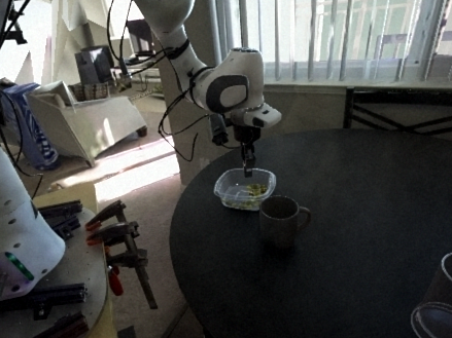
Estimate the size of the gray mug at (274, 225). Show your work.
Physical size ≈ 11.6 cm
Edges: (263, 239), (294, 201)
Apparent size = √((294 − 263)² + (239 − 201)²) = 49 px
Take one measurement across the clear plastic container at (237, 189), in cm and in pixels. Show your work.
Physical size ≈ 16.9 cm
Edges: (214, 189), (273, 189)
Apparent size = 273 − 214 = 59 px
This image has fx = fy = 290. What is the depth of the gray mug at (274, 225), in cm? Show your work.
Depth = focal length × physical size ÷ apparent size = 290 × 11.6 ÷ 49 = 68.7 cm
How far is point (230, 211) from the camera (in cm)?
84.0
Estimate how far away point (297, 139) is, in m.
1.166
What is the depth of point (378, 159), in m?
0.960
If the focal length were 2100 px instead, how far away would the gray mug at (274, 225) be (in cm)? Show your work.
Depth = focal length × physical size ÷ apparent size = 2100 × 11.6 ÷ 49 = 497.1 cm
